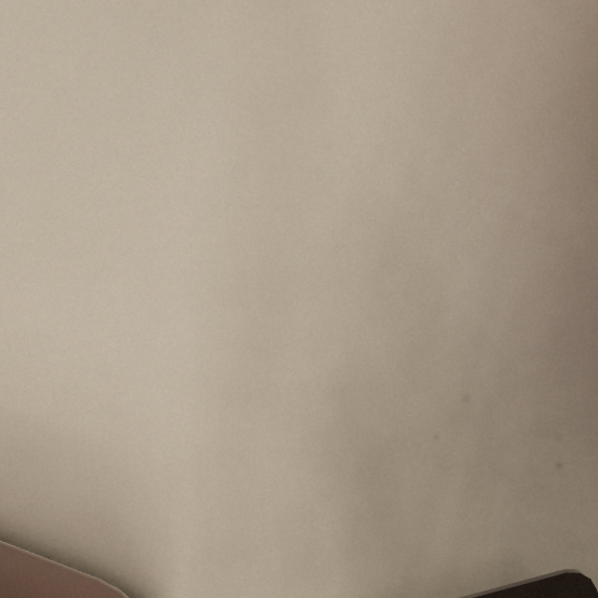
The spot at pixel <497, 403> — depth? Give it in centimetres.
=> Somewhere near 19.9 cm.
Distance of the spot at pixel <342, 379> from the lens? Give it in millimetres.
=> The depth is 202 mm.
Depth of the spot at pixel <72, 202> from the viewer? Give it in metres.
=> About 0.203 m from the camera.
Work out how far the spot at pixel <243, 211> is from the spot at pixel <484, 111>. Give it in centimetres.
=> About 5.2 cm apart.
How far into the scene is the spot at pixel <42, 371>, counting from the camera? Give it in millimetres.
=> Looks like 207 mm.
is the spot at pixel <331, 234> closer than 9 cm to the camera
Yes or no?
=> no
